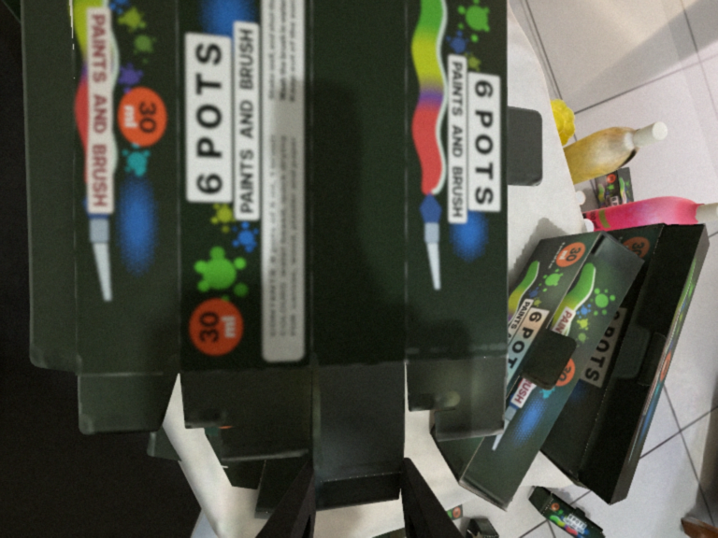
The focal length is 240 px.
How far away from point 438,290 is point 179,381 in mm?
160

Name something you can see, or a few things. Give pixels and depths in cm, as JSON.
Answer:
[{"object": "flattened printed carton", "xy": [158, 249], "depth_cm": 7.5}, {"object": "large yellow paint bottle", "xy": [602, 156], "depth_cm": 35.6}]

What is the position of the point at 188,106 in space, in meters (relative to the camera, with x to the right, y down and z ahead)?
(-0.053, -0.051, 0.075)

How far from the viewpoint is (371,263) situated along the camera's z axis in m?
0.08

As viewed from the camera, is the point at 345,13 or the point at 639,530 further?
the point at 639,530

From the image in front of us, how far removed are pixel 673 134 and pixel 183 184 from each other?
0.98 m

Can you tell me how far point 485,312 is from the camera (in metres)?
0.09

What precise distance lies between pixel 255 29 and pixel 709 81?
1.09 meters

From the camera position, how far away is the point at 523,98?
17.5 centimetres

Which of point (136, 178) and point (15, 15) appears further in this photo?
point (15, 15)

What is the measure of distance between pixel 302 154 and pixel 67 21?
7.9 cm

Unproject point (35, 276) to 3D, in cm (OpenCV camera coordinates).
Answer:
(-9.9, 0.2, 7.4)

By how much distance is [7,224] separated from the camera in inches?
7.23

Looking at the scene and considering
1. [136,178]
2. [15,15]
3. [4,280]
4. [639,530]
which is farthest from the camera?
[639,530]

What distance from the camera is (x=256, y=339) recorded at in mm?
78

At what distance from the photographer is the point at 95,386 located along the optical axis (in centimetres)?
7.4

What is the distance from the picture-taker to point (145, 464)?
0.20m

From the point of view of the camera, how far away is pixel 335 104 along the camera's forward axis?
81 millimetres
